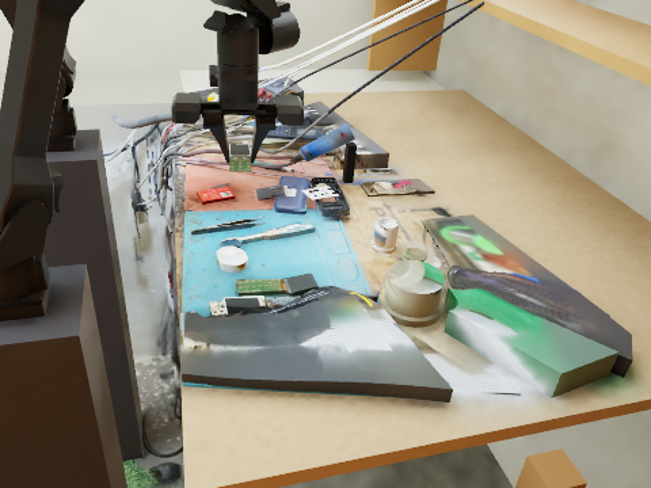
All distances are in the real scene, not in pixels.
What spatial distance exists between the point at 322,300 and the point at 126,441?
958 mm

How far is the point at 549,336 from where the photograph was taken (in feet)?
2.084

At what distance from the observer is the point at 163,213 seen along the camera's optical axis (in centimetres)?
108.7

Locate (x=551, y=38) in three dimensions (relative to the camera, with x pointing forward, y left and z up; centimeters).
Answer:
(85.1, -33.0, 30.0)

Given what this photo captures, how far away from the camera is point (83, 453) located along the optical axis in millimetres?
742

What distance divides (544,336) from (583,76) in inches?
25.44

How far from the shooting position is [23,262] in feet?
2.089

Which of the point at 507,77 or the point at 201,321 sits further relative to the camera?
the point at 507,77

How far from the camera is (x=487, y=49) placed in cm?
137.1

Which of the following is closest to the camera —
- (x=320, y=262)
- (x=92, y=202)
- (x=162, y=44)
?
(x=320, y=262)

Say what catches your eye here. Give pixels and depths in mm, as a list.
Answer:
- beige jar (411, 301): 676 mm
- dark grey tweezers (233, 224): 843 mm
- green white container (549, 353): 613 mm
- dark grey slab (345, 338): 624 mm

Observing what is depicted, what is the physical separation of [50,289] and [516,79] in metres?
1.025

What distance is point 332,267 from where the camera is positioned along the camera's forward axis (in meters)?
0.775

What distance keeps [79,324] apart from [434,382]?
1.297ft

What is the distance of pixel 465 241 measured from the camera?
2.804ft

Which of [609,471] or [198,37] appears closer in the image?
[609,471]

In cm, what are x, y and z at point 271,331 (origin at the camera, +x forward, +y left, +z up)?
(63.1, 5.8, -9.4)

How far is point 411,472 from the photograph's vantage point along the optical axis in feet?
4.775
